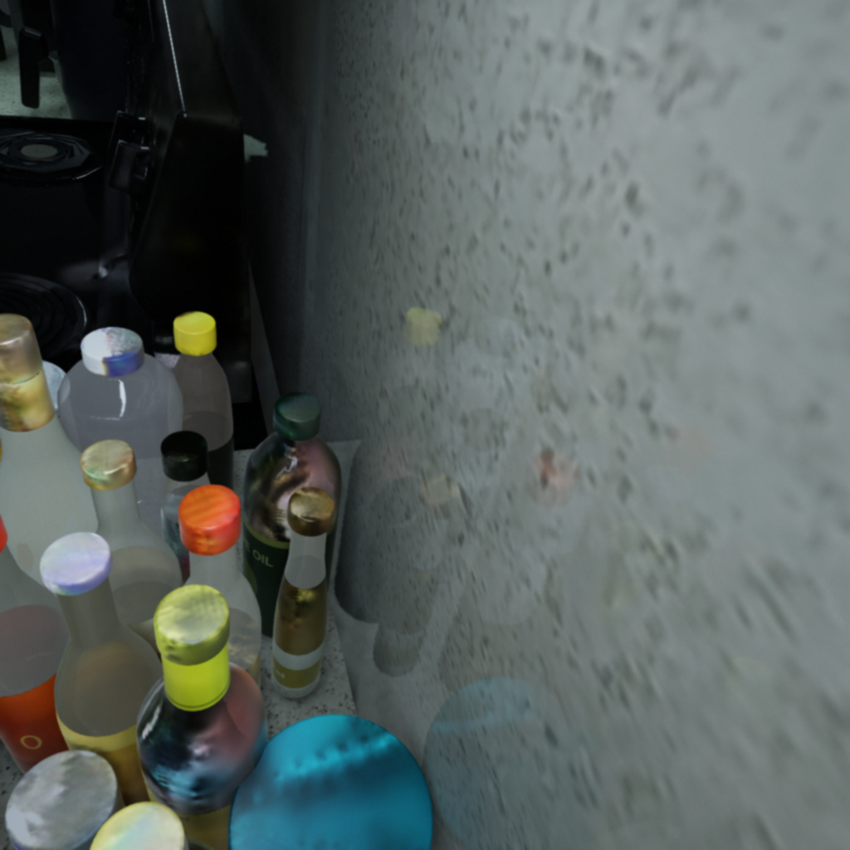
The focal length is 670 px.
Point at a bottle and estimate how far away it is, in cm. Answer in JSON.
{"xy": [304, 647], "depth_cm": 47.0}
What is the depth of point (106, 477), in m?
0.340
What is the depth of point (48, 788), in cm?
33.0
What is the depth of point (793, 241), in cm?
12.1
